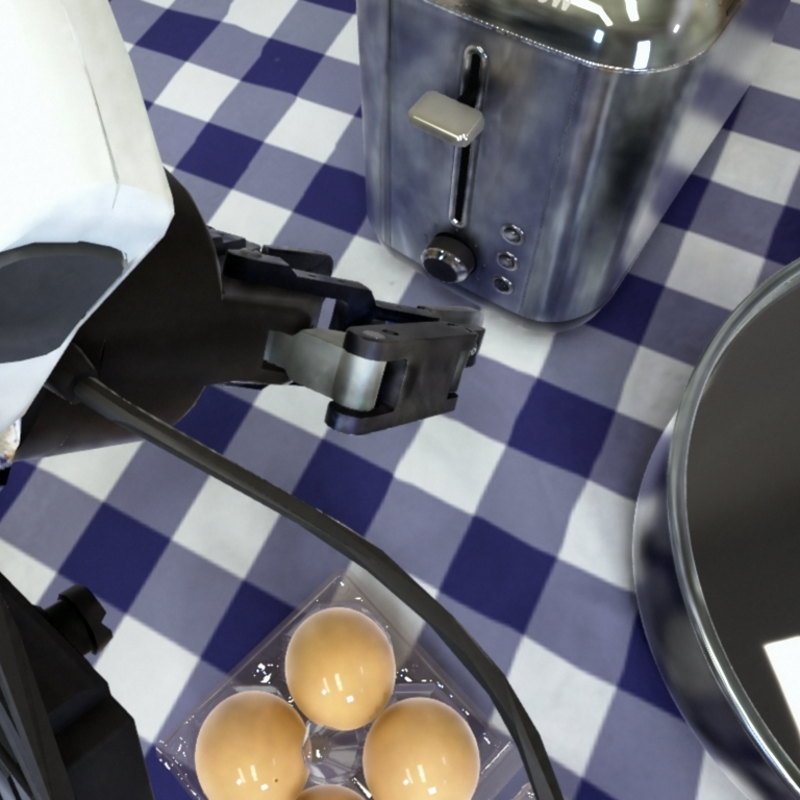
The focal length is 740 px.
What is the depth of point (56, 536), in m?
0.372
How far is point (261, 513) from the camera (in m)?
0.368
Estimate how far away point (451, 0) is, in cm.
26.4
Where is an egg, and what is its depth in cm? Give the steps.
Position in the image: (449, 767)
Edge pixels: (363, 748), (478, 748)
Apparent span = 478 - 363 = 115 px
True span: about 4.3 cm
Depth = focal length * true span / apparent span = 740 * 4.3 / 115 = 27.7 cm
